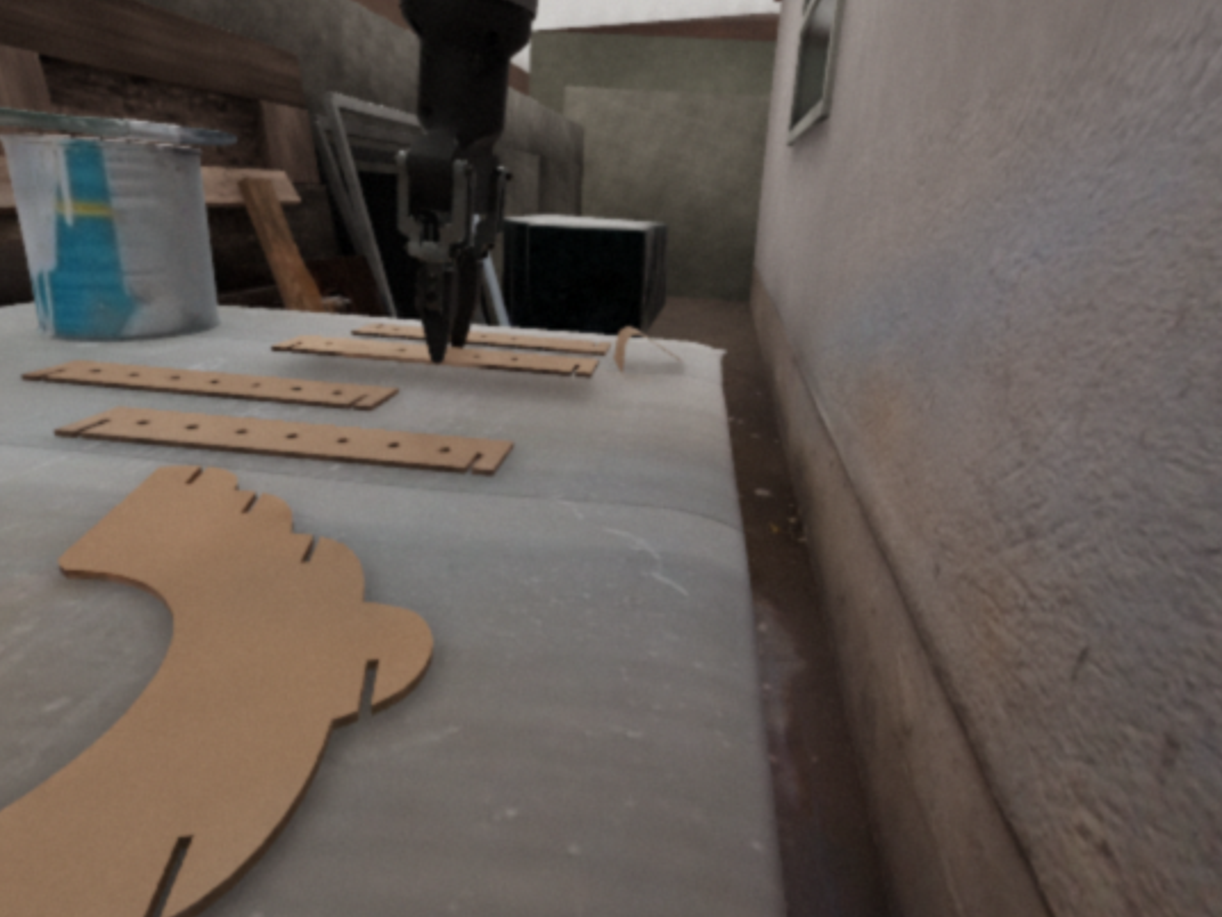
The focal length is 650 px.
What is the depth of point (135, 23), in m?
1.108
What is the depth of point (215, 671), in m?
0.157
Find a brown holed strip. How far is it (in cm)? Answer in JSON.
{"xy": [233, 434], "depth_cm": 29.6}
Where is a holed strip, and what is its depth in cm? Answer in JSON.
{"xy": [327, 345], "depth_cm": 41.4}
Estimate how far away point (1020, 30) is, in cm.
66.3
